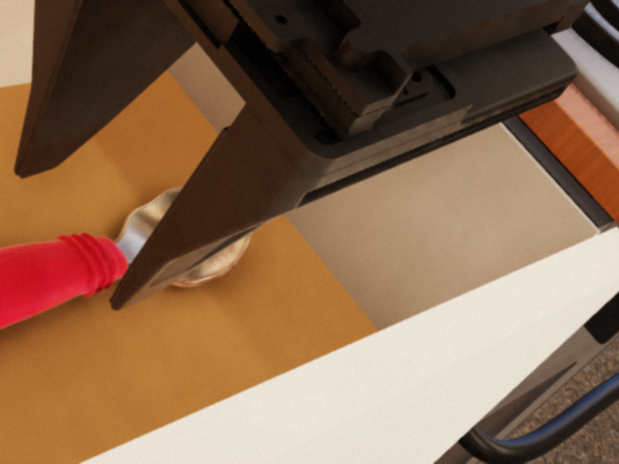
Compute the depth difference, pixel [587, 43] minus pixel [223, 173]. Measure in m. By about 0.134 m.
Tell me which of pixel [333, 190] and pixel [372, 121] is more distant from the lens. Pixel [333, 190], by depth.
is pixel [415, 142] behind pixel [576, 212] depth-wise Nope
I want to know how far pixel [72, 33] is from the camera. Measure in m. That's 0.267 m.
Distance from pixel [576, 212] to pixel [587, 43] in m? Looks like 0.070 m.
